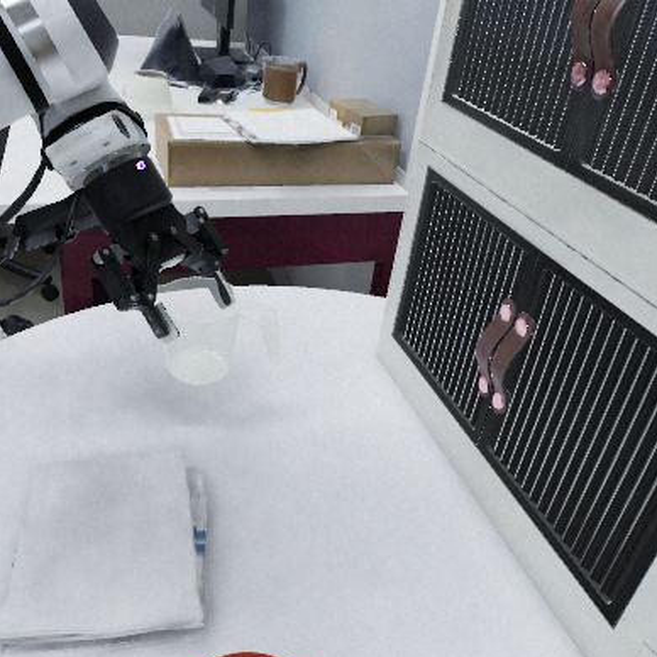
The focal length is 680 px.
Q1. Can you measure the long carton located at column 380, row 165 to the clear jug located at column 204, row 354? No need to be exact.
A1. Roughly 0.8 m.

Q2. How far is the brown mug located at column 275, row 82 from me, looking through this camera? No need to be exact.
A2. Roughly 1.7 m from the viewpoint.

Q3. Estimate depth: the long carton located at column 380, row 165. No need to be exact.
A3. About 1.3 m.

Q4. checking depth order, the flat white rectangle located at column 266, row 129 or the clear jug located at column 204, row 354 nearer the camera?
A4. The closer one is the clear jug.

